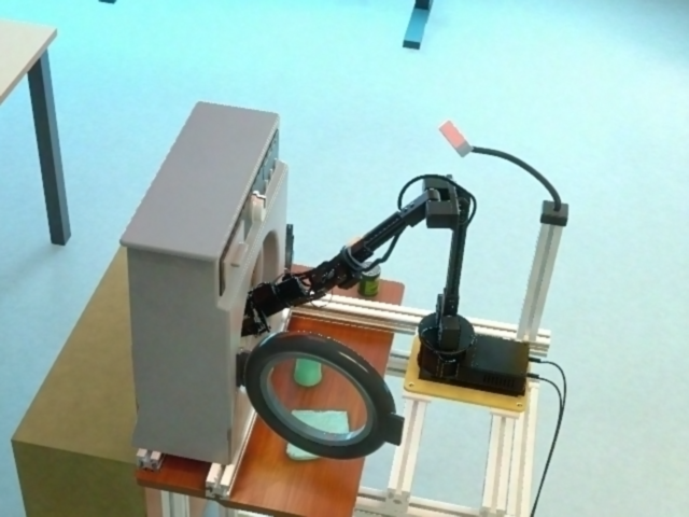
| the surface at (x=384, y=340) behind the washing machine soap drawer at (x=235, y=251) (depth) | 0.5 m. |
| the grey washing machine door at (x=318, y=396) depth (from camera) | 1.7 m. |
| distance camera to the washing machine dial at (x=256, y=208) | 1.7 m. |
| the surface at (x=469, y=327) z-depth | 1.9 m. |
| depth of the surface at (x=142, y=212) | 1.6 m. |
| the surface at (x=280, y=507) camera distance | 1.8 m. |
| estimated depth of the surface at (x=137, y=331) | 1.6 m. |
| the surface at (x=185, y=164) z-depth | 1.7 m. |
